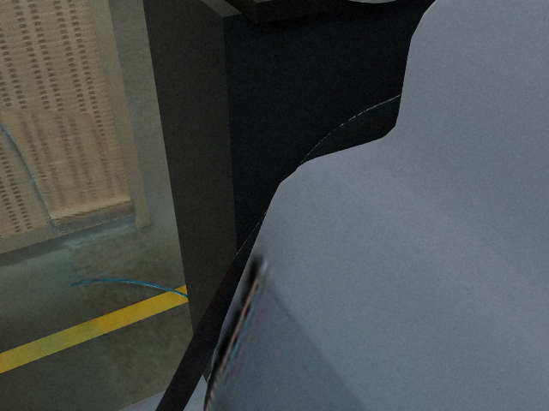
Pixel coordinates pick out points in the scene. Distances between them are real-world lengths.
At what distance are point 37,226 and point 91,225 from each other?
11.7cm

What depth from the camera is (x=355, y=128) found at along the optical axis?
0.256m

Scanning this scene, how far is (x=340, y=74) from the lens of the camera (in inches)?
11.27

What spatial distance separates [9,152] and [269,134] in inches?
37.32

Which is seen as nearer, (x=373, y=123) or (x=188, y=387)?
(x=373, y=123)

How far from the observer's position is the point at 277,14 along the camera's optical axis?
0.763 ft

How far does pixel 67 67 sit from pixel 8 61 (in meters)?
0.102

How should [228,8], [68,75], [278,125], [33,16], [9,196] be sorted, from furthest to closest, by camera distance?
1. [9,196]
2. [68,75]
3. [33,16]
4. [278,125]
5. [228,8]

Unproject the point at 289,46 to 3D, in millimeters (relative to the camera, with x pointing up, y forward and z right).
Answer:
(78, 262, 7)

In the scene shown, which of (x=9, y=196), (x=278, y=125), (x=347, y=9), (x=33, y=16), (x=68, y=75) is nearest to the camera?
(x=347, y=9)

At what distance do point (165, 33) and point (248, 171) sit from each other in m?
0.107

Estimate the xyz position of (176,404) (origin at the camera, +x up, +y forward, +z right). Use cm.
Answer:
(-11.0, 29.5, -5.4)

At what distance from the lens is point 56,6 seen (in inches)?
37.89

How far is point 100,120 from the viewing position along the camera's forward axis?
112.3 cm

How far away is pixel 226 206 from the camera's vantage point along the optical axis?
31.8 centimetres

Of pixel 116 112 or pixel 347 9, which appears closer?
pixel 347 9

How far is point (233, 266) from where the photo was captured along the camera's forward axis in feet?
0.932

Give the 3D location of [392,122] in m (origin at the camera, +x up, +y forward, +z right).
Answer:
(0.038, 0.247, 0.054)

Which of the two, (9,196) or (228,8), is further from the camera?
(9,196)

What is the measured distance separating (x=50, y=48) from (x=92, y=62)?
0.080 m

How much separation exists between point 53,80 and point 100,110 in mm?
110

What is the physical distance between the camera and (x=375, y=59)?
0.292 metres

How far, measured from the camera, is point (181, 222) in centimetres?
45.4
